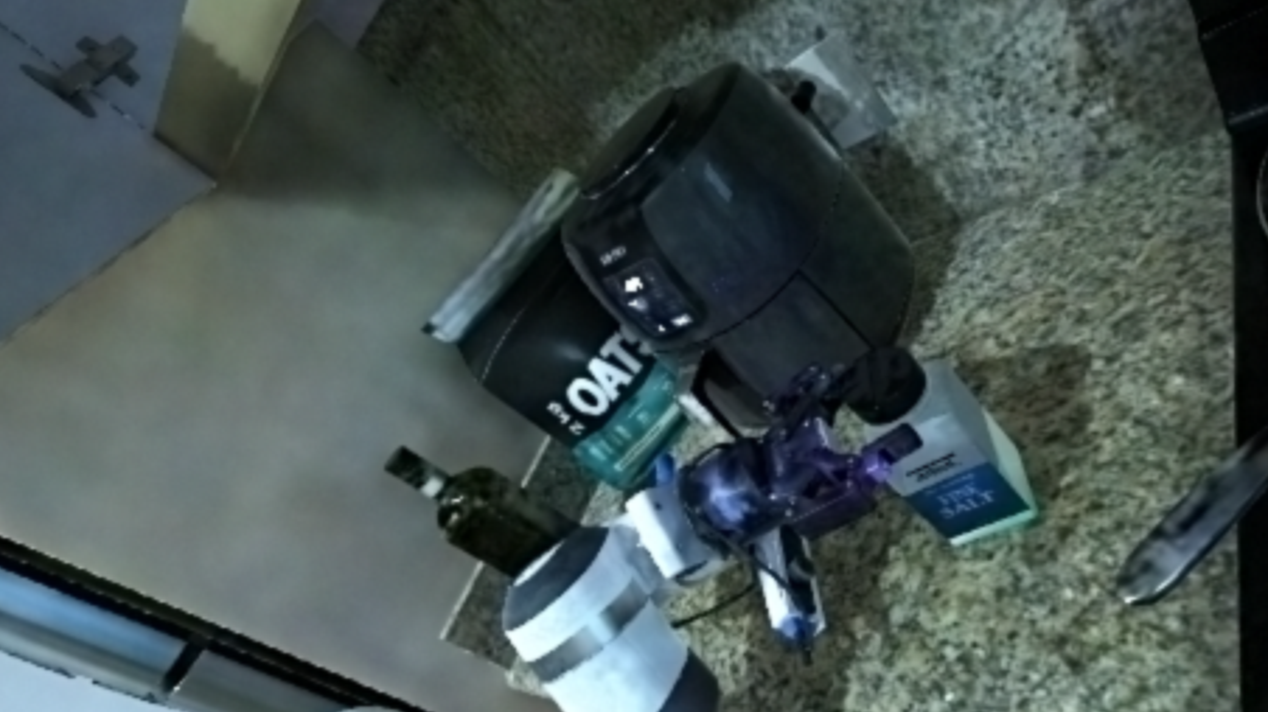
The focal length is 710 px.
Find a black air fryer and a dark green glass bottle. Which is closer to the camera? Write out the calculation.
Black air fryer: pixel (666, 250), depth: about 64.6 cm
Dark green glass bottle: pixel (483, 511), depth: about 73.7 cm
Depths: 64.6 < 73.7
Closer to the camera: black air fryer
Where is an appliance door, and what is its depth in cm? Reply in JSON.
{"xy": [119, 657], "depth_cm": 70.1}
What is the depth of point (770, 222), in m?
0.648
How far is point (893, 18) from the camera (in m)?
0.663
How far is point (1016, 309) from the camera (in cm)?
69.0
